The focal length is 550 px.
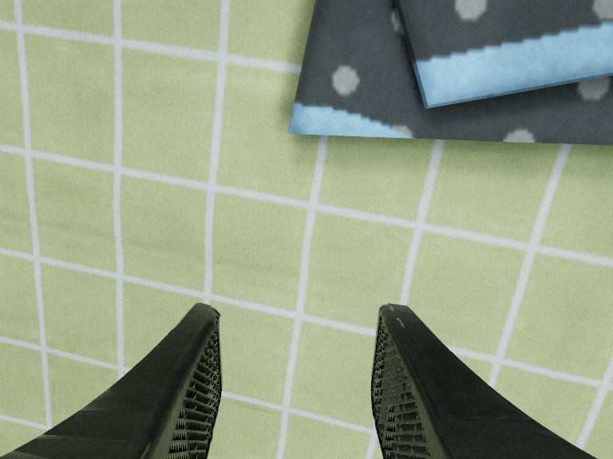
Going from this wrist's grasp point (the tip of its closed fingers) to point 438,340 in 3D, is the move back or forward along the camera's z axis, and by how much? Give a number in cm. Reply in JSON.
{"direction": "back", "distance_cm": 2.2}

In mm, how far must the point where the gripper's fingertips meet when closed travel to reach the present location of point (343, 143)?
89

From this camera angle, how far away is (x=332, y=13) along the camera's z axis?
16.6cm

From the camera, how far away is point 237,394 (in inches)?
9.44

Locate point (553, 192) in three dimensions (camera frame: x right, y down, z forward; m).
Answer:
(0.081, -0.012, 0.181)

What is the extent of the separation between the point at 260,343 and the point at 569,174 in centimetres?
13.3

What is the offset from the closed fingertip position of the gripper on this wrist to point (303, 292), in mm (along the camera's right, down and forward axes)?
(0, 1, 94)

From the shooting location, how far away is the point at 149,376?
3.34 inches

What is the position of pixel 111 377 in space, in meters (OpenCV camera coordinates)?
(-0.090, 0.068, 0.252)

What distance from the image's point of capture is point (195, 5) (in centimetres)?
18.3

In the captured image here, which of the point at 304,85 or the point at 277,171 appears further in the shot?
the point at 277,171

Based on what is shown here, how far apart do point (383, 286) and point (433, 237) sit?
0.027 meters

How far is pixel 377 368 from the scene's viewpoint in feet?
0.376

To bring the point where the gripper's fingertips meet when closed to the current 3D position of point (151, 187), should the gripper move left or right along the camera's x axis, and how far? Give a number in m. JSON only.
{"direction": "left", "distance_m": 0.059}

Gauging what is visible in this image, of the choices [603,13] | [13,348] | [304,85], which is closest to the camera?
[603,13]

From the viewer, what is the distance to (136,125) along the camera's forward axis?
0.668ft

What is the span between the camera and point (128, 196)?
21.5cm

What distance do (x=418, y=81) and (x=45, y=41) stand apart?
13.5 cm

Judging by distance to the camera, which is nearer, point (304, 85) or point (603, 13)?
point (603, 13)

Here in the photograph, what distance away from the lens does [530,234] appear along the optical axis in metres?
0.187

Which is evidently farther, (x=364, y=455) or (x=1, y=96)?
(x=364, y=455)

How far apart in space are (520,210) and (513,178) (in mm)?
12

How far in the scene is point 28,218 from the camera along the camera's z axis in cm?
22.9

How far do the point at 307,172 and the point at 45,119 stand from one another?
0.343 ft

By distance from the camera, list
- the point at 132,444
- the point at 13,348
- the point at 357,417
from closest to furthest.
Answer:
the point at 132,444, the point at 357,417, the point at 13,348

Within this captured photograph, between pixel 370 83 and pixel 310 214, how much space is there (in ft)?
0.177

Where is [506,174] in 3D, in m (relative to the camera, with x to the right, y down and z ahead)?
(0.066, -0.018, 0.182)
